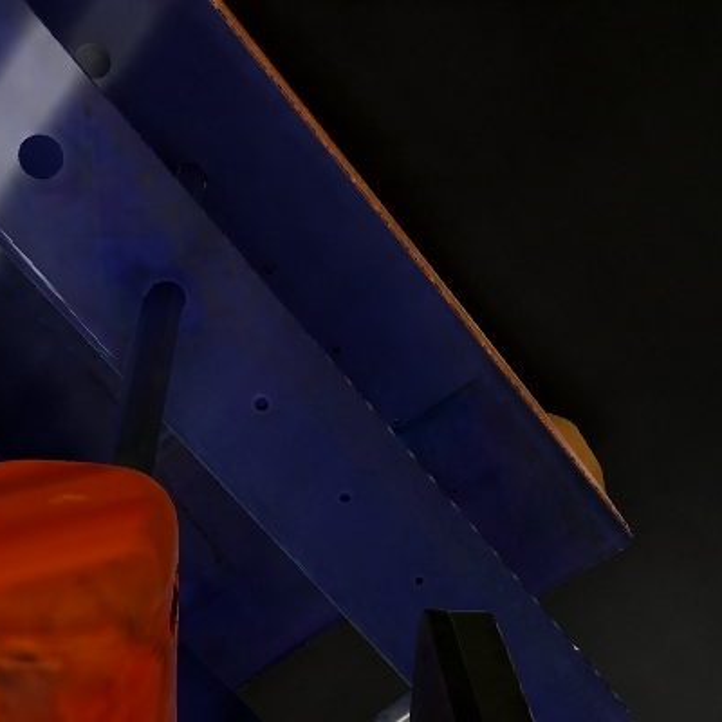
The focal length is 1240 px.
Input: How far sideways must you move the gripper to be aligned with the surface at (686, 500)? In centimetres, please. Answer in JSON. Positive means right.
Output: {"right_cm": 12.2}
Input: Do I correct left or right to get aligned with the surface at (457, 29)? Answer in JSON.
Output: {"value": "right"}
Input: Where does the surface at (457, 29) lie vertically with respect to the gripper's line of approach, according to the wrist camera? In centimetres, please. Answer in JSON. Use signs: + is down.
Output: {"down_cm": -3.5}
